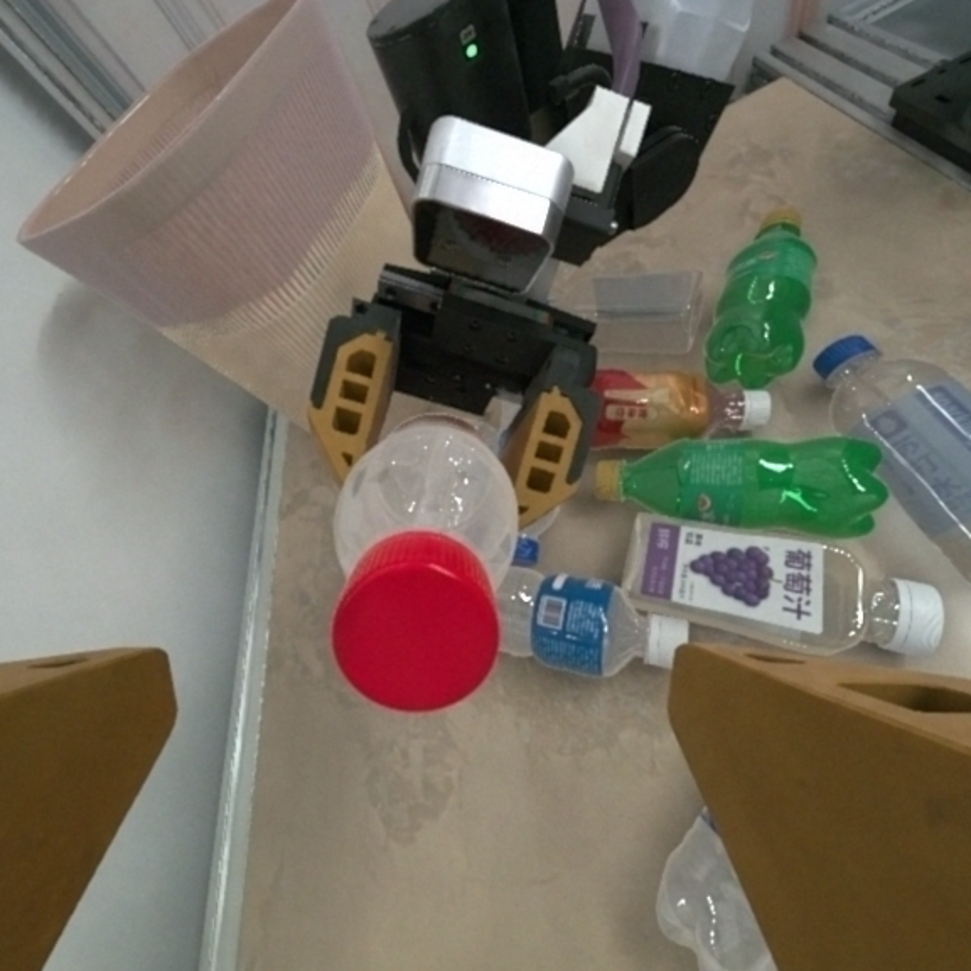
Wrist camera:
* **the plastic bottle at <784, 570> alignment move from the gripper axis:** right: 0.205 meters, then down: 0.058 meters
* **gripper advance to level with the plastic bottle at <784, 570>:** 0.175 meters
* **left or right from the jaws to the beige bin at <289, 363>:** left
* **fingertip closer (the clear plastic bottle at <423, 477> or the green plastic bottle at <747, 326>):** the clear plastic bottle
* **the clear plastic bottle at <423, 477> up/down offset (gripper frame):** up: 0.024 meters
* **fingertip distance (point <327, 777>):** 0.363 meters
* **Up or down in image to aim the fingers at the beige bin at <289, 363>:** up
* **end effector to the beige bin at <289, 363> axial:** 0.320 meters
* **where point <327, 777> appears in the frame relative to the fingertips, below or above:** below
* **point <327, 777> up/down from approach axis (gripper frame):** down: 0.264 meters
